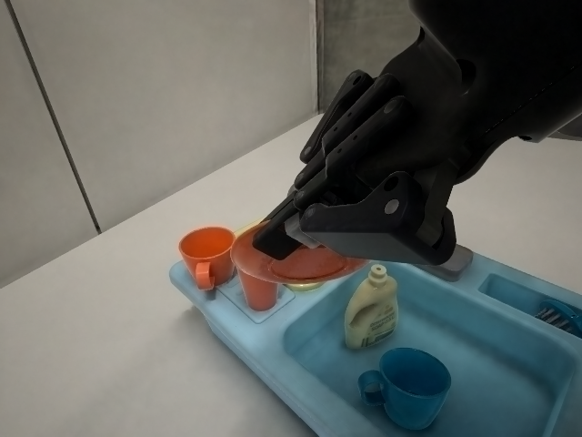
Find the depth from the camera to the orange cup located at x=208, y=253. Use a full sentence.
The camera is separated from the orange cup located at x=208, y=253 by 40.0 cm.

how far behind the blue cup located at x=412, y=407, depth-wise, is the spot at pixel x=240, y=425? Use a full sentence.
The extra depth of the spot at pixel x=240, y=425 over the blue cup located at x=412, y=407 is 6.7 cm.

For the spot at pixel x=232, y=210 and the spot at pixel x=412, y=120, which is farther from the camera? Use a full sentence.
In this photo, of the spot at pixel x=232, y=210 and the spot at pixel x=412, y=120, the more distant one is the spot at pixel x=232, y=210.

